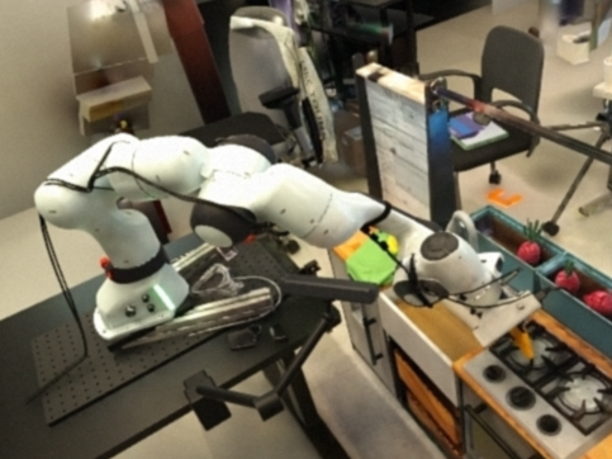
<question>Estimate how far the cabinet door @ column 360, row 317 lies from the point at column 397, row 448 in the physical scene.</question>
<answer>0.43 m</answer>
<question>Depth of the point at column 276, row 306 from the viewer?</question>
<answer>1.31 m</answer>
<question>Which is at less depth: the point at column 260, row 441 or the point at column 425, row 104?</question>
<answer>the point at column 425, row 104</answer>
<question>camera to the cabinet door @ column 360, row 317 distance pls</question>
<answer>1.76 m</answer>
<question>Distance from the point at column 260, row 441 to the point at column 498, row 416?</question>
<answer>0.96 m</answer>
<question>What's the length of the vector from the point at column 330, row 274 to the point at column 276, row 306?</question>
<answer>1.17 m</answer>
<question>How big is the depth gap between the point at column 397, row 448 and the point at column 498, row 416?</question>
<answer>0.55 m</answer>
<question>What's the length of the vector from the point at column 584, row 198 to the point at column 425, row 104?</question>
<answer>1.61 m</answer>
